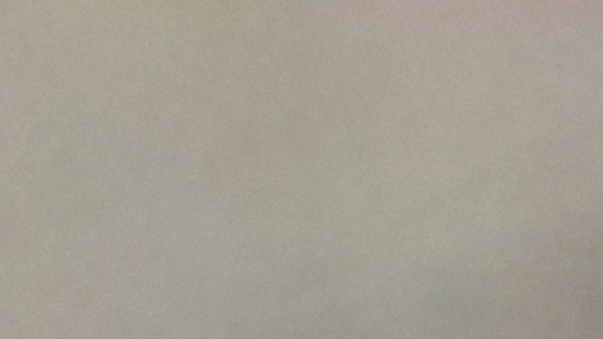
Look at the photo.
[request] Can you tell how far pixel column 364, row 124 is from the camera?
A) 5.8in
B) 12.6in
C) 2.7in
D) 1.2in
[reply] B
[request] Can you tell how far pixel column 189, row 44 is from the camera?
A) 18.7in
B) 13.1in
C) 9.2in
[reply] B
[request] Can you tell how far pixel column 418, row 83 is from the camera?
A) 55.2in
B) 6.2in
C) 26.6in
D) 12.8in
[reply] D
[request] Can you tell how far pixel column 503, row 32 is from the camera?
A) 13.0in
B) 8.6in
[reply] A
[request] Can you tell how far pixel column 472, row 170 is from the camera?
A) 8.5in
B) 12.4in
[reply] B
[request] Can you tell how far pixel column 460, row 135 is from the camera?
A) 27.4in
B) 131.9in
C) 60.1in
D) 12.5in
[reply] D
